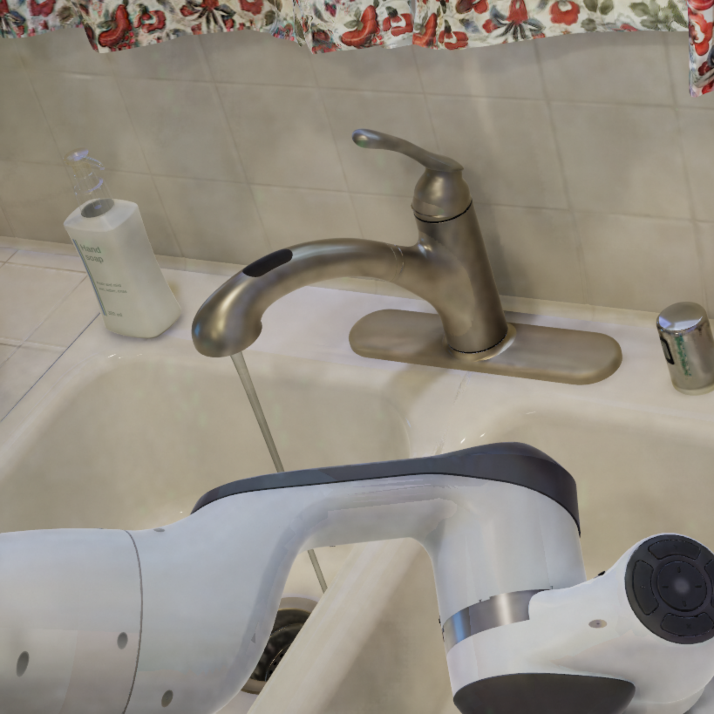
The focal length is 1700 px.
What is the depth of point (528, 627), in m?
1.018
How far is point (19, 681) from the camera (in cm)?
88.3
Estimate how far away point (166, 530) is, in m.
0.958
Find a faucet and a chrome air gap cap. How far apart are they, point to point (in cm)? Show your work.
Faucet: pixel (465, 303), depth ≈ 145.6 cm
Chrome air gap cap: pixel (680, 342), depth ≈ 137.8 cm
Gap in the image plane ≈ 17.6 cm
Depth gap = 145.6 - 137.8 = 7.8 cm
Distance = √(gap in the image plane² + depth gap²) = √(17.6² + 7.8²) = 19.3 cm
